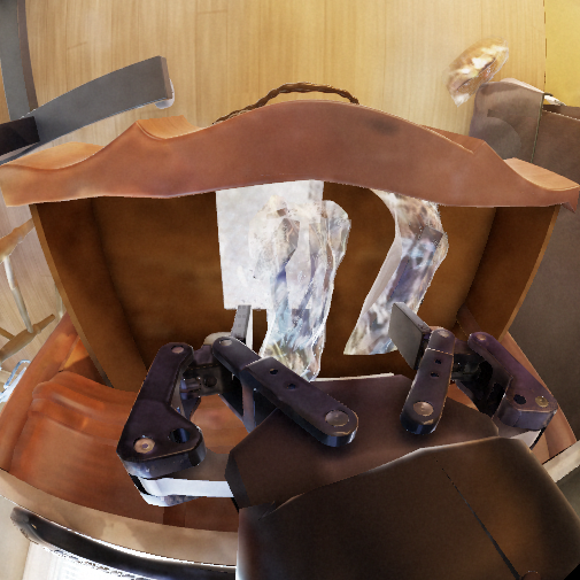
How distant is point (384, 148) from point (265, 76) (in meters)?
0.422

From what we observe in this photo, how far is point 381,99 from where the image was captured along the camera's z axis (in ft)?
1.457

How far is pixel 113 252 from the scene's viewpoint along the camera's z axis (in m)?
0.240

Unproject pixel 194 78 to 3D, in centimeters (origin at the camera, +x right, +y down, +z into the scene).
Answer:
(-16.4, -37.2, 40.2)

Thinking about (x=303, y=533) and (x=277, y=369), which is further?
(x=277, y=369)

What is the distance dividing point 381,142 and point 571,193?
6.83 inches

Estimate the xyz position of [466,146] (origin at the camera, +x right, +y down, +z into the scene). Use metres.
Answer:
(0.107, -0.082, 0.137)

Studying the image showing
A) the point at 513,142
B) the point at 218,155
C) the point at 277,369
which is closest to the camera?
the point at 277,369

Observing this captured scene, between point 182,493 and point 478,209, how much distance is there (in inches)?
11.91

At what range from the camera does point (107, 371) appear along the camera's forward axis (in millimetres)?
240

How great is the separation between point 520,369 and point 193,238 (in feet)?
0.796

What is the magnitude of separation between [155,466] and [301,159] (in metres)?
0.136

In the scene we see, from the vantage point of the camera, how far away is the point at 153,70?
300 millimetres

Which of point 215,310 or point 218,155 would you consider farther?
point 215,310

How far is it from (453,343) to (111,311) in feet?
0.943

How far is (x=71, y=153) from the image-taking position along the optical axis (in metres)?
0.154

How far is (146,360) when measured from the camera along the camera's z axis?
32.7 centimetres

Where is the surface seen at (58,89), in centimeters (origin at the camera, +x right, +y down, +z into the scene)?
(-46.9, -40.3, 35.6)

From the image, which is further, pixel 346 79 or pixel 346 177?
pixel 346 79

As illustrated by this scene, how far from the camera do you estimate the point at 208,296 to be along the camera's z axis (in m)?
0.275

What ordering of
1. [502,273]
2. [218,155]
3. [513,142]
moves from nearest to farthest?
[218,155] → [502,273] → [513,142]

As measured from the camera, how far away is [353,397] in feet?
0.288

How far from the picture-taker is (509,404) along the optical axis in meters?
0.074
